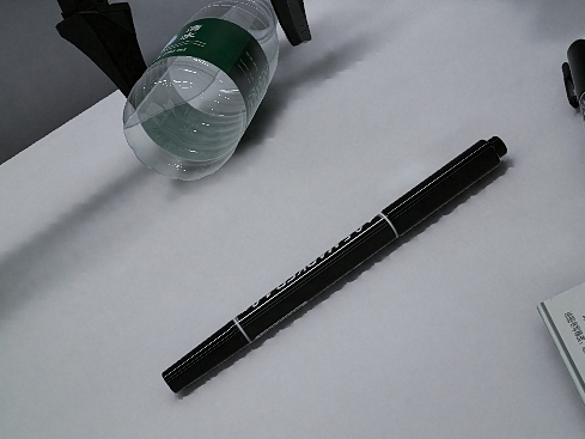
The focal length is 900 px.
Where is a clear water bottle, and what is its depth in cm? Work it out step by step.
Location: (225, 67)
Opposite edges: (157, 55), (255, 112)
Span in the image = sqrt((255 - 157)**2 + (112 - 55)**2) = 113 px
True span ~ 5.8 cm
Distance = focal length * true span / span in the image = 900 * 5.8 / 113 = 46.2 cm
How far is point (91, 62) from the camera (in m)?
0.77
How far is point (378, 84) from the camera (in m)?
0.45
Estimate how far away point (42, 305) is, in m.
0.43
